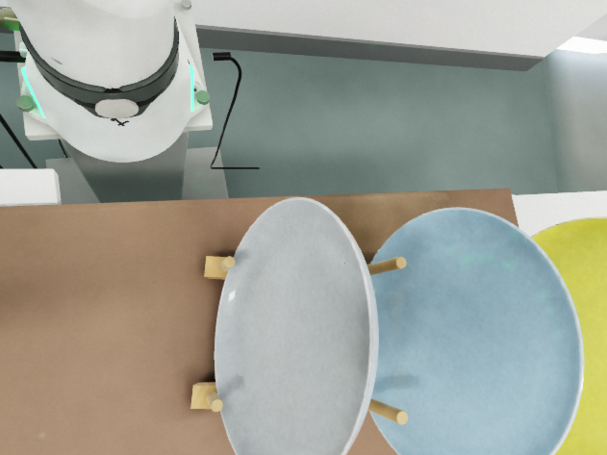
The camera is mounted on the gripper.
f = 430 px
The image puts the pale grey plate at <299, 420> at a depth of 27.9 cm.
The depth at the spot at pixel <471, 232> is 30.5 cm.
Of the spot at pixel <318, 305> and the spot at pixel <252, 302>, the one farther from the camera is the spot at pixel <252, 302>.
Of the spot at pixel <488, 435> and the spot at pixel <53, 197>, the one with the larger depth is the spot at pixel <53, 197>.
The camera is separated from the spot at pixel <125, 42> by 31.2 cm.
